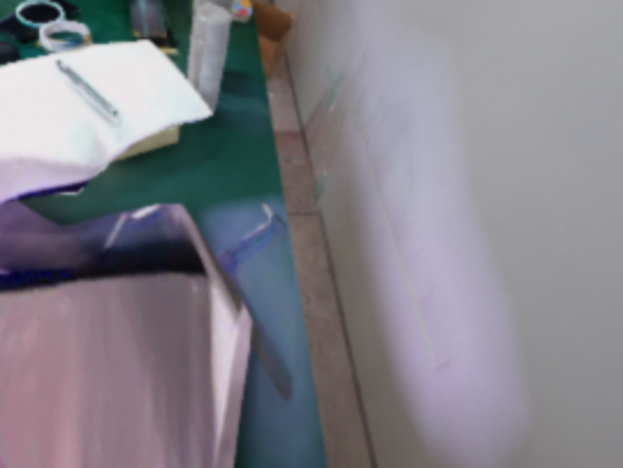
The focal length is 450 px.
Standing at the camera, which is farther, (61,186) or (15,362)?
(61,186)

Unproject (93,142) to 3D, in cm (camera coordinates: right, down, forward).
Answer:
(-33.7, -15.3, 66.9)

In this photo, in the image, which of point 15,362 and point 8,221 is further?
point 8,221

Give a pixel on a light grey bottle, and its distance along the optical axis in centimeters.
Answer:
(207,45), 69.0 centimeters

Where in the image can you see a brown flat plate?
(144,19)

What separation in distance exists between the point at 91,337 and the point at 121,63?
1.513 ft

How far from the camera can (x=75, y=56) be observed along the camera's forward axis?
28.87 inches

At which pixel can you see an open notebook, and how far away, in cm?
[47,112], 66.5 cm

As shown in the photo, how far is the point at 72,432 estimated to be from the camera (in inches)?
21.14

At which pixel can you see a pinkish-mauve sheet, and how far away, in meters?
(123,339), 0.592 meters

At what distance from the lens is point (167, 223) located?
699 mm

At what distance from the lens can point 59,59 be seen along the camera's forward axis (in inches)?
28.41

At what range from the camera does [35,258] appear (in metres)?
0.61

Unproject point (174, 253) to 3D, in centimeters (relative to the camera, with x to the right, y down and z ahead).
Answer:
(-20.3, 1.1, 67.8)

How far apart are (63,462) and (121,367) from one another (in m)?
0.10

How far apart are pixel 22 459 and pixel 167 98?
1.665ft

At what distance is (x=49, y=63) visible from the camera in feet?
2.33

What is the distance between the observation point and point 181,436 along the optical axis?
56.9cm

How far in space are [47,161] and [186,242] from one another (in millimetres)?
226

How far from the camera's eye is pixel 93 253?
0.64 metres
